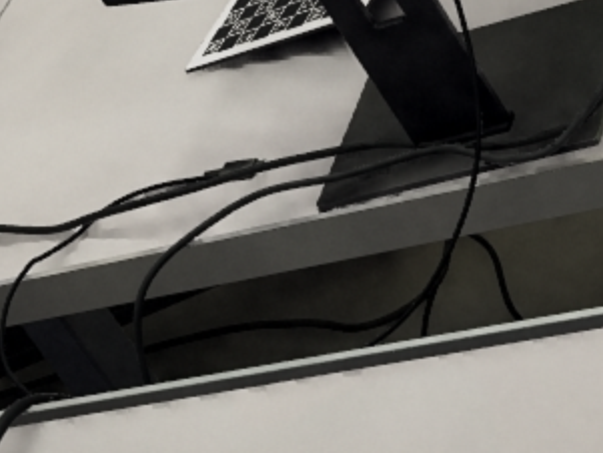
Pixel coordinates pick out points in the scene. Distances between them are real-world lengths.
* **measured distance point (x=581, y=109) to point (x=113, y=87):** 56 centimeters
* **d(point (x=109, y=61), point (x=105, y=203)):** 23 centimeters
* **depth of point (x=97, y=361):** 270 centimeters
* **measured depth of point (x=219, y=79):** 235 centimeters
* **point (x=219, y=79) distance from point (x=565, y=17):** 34 centimeters
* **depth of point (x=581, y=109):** 200 centimeters
